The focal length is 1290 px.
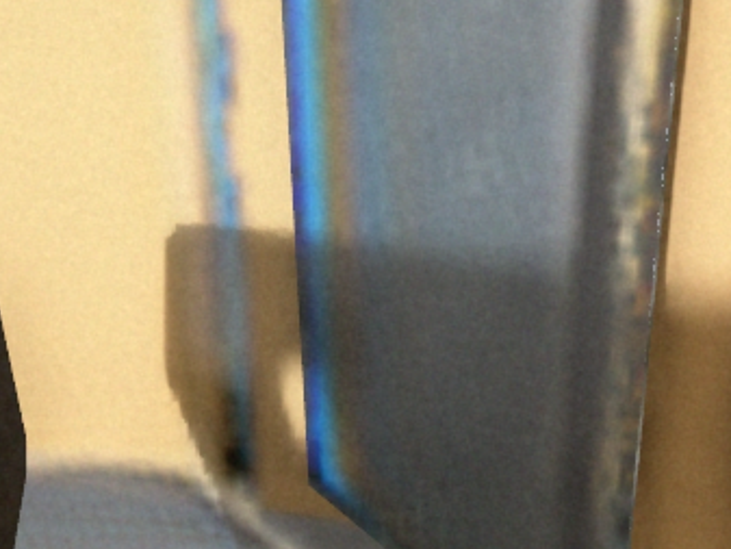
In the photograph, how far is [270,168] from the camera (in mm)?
92

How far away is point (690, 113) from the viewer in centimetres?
8.6

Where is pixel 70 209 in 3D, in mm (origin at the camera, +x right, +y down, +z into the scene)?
(-22, -5, 98)

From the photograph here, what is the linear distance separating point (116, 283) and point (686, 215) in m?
0.043

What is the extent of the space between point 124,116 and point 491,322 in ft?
0.099

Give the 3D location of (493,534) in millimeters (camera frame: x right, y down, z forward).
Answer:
(10, 20, 99)

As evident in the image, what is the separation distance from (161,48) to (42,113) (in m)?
0.011

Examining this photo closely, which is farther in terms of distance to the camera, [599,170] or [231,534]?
[231,534]

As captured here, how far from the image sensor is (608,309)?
8.9 cm

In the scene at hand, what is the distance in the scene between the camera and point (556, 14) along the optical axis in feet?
0.269

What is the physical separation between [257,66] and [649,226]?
0.095ft

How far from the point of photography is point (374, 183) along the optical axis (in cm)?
9.0

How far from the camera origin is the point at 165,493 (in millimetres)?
107

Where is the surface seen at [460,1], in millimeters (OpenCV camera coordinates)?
(6, -18, 83)

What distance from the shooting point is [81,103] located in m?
0.094

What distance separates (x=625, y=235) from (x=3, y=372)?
0.135 ft

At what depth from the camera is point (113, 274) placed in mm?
99

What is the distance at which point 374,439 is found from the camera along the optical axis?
9.8 centimetres
